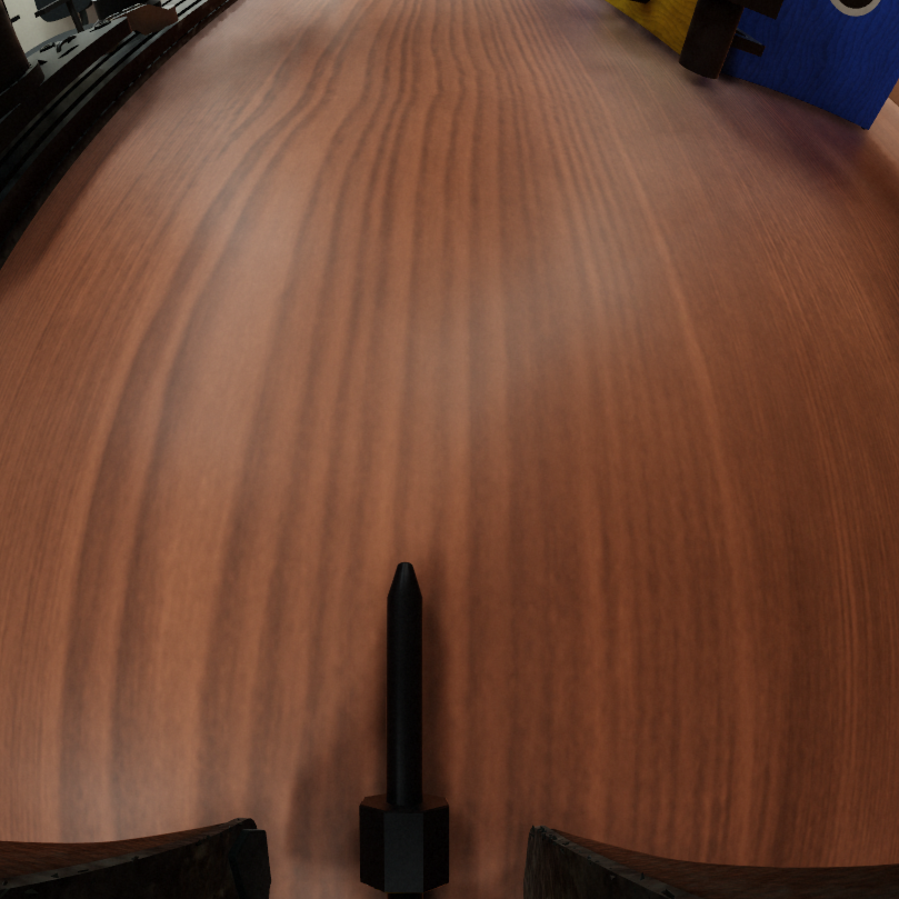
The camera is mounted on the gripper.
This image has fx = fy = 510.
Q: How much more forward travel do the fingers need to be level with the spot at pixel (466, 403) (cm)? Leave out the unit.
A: 3.2
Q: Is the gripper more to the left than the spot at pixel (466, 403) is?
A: Yes.
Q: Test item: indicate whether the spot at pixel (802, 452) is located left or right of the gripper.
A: right
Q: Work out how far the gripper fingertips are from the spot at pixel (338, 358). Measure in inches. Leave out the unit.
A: 4.0
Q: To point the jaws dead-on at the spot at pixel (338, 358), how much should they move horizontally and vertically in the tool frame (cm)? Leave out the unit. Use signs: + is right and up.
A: [-1.4, 9.4]
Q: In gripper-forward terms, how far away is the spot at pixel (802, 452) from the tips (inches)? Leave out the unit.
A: 1.2
